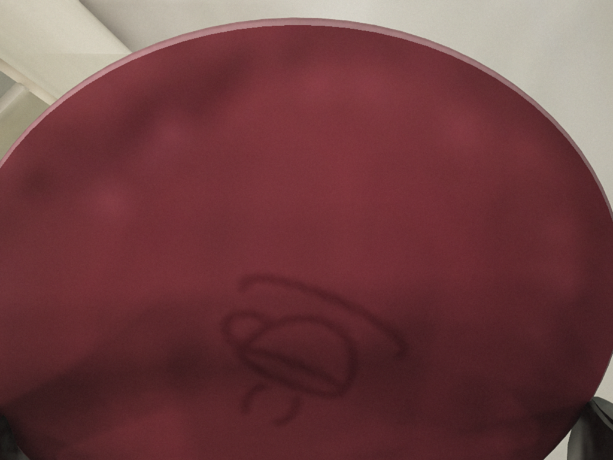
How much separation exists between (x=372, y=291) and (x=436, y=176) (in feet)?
0.059

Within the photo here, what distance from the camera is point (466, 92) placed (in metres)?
0.070

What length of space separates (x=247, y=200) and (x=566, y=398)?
5.7 centimetres

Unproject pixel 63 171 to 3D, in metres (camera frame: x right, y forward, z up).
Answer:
(-0.029, 0.073, 0.007)

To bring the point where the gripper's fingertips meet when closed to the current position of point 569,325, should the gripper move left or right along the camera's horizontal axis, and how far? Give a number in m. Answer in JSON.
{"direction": "right", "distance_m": 0.038}

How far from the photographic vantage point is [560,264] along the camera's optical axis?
82mm

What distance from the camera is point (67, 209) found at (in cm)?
7.5

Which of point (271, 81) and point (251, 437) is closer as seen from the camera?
point (271, 81)

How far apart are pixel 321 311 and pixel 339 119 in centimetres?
2.7

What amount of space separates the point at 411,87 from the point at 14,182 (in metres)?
0.047

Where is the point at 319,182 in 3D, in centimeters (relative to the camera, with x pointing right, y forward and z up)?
(0.2, 7.5, 0.6)

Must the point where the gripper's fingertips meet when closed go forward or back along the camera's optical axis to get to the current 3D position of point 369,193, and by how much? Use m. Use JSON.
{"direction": "back", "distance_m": 0.022}

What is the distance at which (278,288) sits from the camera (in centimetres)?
8.2

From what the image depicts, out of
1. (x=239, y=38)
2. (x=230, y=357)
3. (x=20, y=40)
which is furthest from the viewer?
(x=20, y=40)

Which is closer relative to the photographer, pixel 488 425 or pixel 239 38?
pixel 239 38

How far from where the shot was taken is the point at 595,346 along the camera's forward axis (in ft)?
0.290

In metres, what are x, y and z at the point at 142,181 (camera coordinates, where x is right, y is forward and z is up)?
(-0.020, 0.074, 0.006)

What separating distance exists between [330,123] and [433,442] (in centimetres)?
5.5

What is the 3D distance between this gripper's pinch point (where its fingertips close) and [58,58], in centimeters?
13.8

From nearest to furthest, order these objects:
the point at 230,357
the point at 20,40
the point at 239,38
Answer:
the point at 239,38 < the point at 230,357 < the point at 20,40

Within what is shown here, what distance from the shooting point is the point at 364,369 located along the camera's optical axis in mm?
89

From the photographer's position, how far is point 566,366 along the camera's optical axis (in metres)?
0.090

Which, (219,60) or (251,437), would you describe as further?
(251,437)

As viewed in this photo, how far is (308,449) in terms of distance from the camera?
9.7 cm

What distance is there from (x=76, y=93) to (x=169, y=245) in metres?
0.021

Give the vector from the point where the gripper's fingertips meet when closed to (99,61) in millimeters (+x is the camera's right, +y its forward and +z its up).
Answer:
(-68, 111, 89)

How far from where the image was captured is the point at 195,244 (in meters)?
0.078
